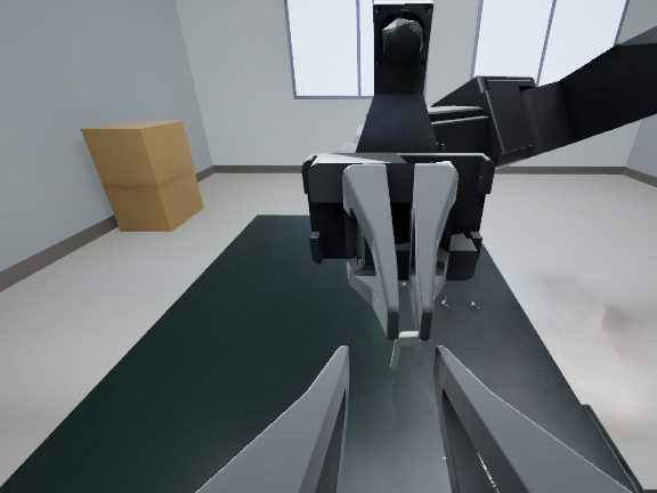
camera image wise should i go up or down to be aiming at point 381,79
up
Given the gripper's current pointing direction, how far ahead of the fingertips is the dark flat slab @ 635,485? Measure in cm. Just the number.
8.6
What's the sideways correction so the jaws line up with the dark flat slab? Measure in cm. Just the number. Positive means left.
-23.6
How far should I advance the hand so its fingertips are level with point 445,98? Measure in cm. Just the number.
34.6
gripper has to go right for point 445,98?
yes
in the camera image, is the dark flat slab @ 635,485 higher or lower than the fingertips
lower
